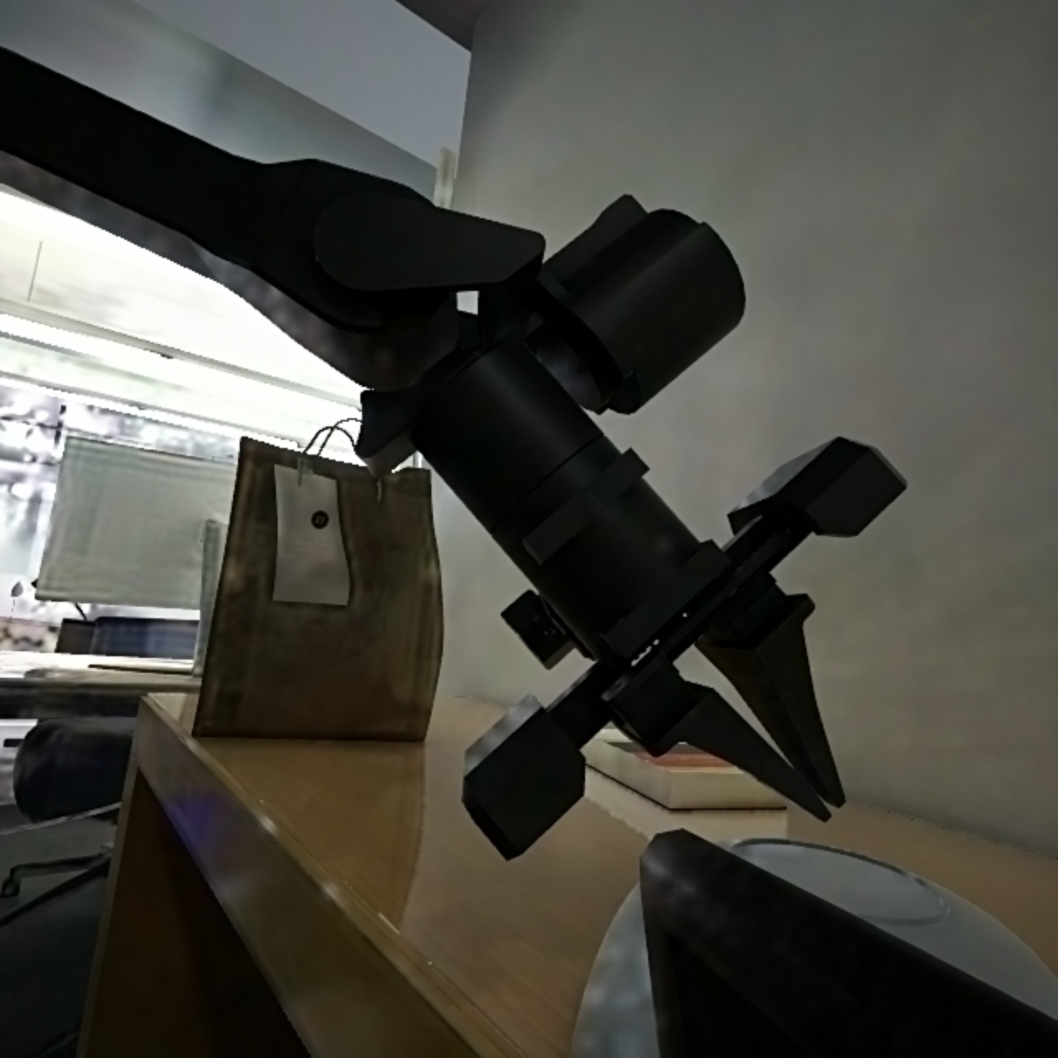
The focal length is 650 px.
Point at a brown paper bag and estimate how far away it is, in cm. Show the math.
Pixel: (305, 572)
Edge pixels: (221, 568), (442, 604)
Size in pixels = sqrt((442 - 221)^2 + (604 - 568)^2) = 224 px
True size: about 24.6 cm
Depth = focal length * true size / size in pixels = 650 * 24.6 / 224 = 71.4 cm
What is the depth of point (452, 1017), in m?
0.253
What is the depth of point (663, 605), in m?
0.213
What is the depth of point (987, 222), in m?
0.668
